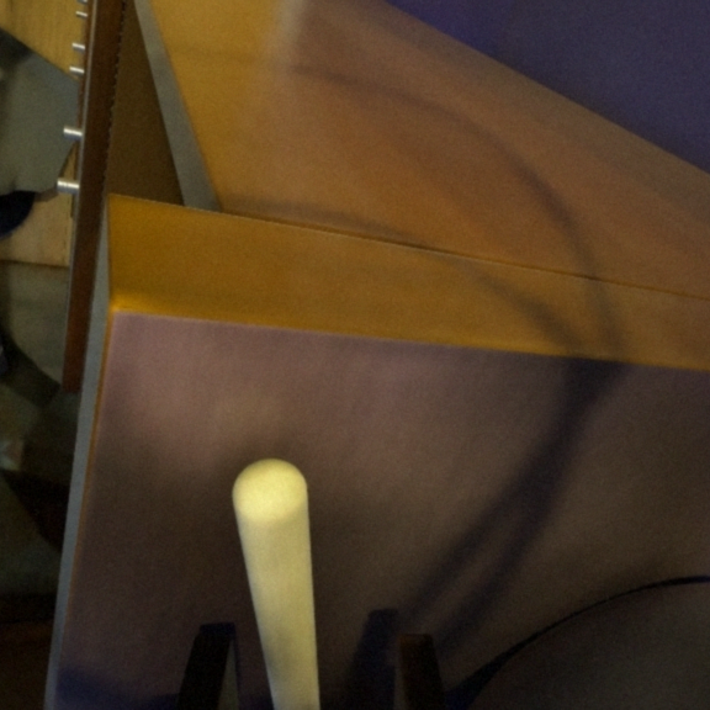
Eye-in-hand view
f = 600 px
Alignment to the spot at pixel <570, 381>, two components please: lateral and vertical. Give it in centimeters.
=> 4.6 to the right, 5.7 up
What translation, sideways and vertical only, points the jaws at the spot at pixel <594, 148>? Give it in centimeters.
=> 14.6 to the right, 9.2 up
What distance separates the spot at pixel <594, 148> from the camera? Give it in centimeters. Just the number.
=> 33.2
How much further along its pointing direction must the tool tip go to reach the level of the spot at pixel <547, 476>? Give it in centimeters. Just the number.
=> 2.2
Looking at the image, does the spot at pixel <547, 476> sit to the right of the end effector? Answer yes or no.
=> yes
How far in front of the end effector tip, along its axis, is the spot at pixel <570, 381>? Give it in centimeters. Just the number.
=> 1.1
